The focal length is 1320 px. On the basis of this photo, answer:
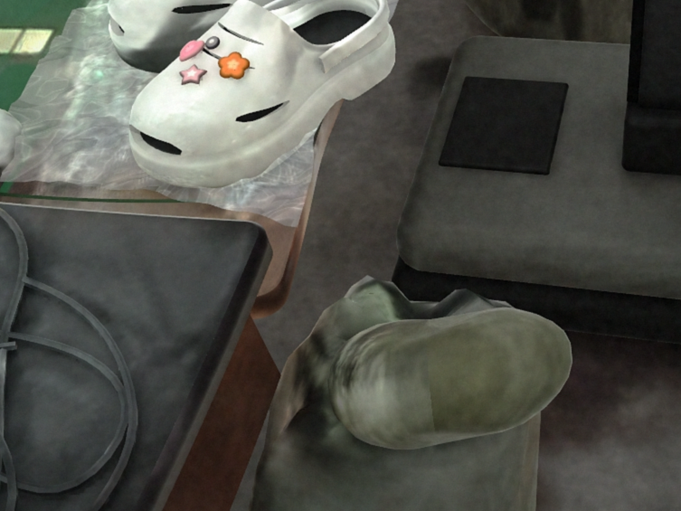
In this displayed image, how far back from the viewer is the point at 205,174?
3.316 feet

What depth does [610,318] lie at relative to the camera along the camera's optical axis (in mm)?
1709

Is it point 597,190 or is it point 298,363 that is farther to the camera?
point 597,190

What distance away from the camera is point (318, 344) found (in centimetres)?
97.8

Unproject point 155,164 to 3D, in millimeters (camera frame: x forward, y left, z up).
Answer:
(1017, 143, 71)

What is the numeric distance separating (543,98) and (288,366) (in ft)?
3.21

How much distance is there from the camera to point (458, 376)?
85.4 cm

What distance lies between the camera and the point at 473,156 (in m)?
1.79

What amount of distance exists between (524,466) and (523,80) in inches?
38.46

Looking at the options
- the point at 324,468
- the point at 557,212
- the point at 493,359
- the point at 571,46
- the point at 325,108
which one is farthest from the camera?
the point at 571,46

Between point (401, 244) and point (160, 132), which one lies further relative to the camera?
point (401, 244)

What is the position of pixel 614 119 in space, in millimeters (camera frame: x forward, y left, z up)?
(1830, -377, 187)

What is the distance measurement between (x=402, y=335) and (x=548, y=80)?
42.43 inches

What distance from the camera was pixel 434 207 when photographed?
173.5 cm

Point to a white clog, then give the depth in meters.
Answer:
(240,106), 1.006 meters

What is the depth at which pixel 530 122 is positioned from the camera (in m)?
1.83

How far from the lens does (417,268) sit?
1750 millimetres

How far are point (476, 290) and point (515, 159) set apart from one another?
187 mm
